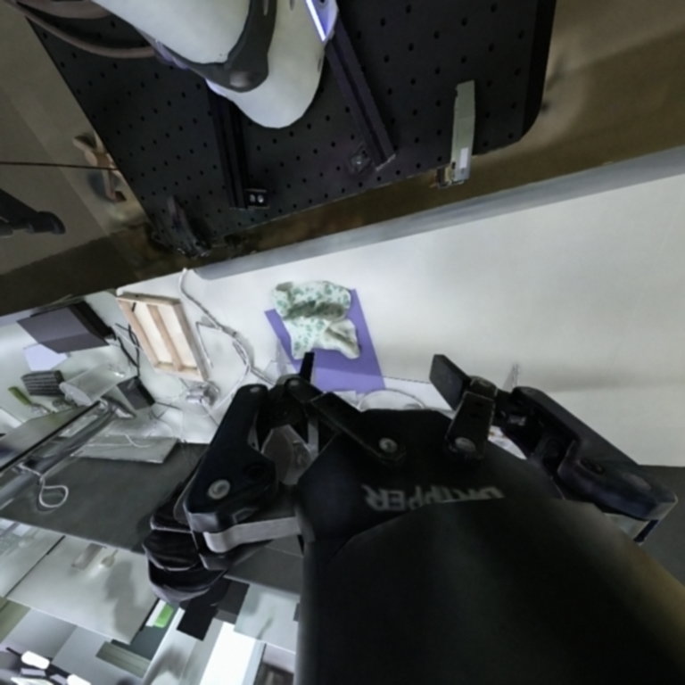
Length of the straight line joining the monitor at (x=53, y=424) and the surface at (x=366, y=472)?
Approx. 136.8 cm
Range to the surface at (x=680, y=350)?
Approx. 44.5 cm
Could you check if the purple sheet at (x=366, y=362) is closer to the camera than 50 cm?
No
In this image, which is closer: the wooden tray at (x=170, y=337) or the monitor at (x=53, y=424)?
The wooden tray
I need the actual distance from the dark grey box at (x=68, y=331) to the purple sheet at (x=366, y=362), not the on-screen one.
Approx. 97.0 cm
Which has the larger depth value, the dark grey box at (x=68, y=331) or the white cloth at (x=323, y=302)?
The dark grey box
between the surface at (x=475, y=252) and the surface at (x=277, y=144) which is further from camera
The surface at (x=475, y=252)
